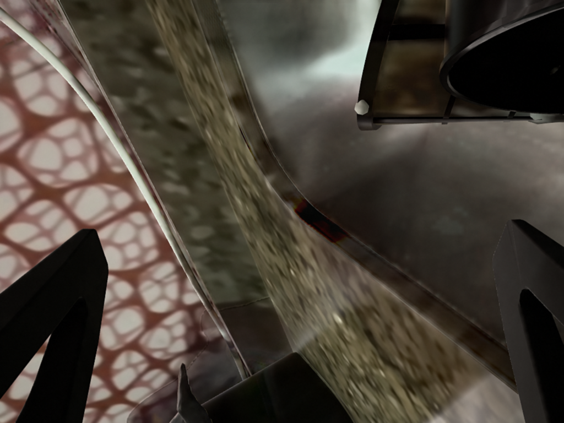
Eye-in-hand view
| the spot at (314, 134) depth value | 0.353 m |
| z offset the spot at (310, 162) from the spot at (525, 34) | 0.156 m |
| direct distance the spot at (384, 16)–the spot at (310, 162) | 0.156 m |
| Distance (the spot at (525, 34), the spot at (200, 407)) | 0.365 m |
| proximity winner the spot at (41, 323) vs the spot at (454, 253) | The spot at (41, 323) |
